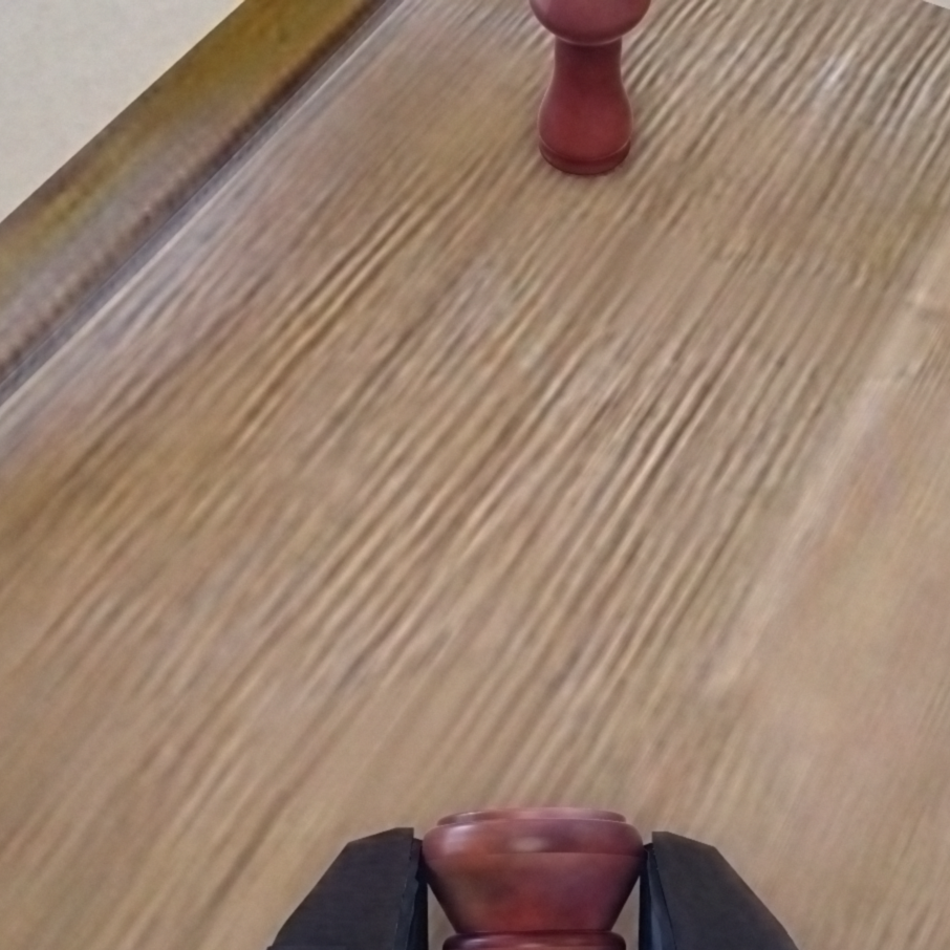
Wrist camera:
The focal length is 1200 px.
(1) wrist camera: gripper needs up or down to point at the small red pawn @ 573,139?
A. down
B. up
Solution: B
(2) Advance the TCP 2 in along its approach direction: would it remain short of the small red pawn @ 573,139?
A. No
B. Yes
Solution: B
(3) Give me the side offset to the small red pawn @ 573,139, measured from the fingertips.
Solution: right: 0.5 in
